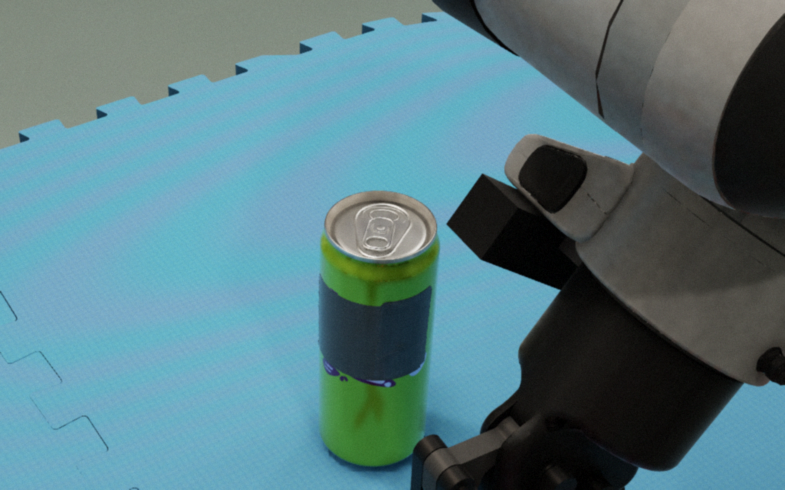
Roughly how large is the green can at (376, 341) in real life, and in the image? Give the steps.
Actual size ≈ 14.8 cm
Edge pixels: (373, 466), (381, 190)
Size in pixels = √((381 − 373)² + (466 − 190)²) = 276 px
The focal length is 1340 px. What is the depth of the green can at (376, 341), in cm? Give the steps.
Distance = focal length × actual size ÷ size in pixels = 1340 × 14.8 ÷ 276 = 71.9 cm
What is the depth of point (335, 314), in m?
0.647
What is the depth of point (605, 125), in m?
0.986
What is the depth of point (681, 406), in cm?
47.9
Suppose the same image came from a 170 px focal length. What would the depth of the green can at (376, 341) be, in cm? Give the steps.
Distance = focal length × actual size ÷ size in pixels = 170 × 14.8 ÷ 276 = 9.1 cm
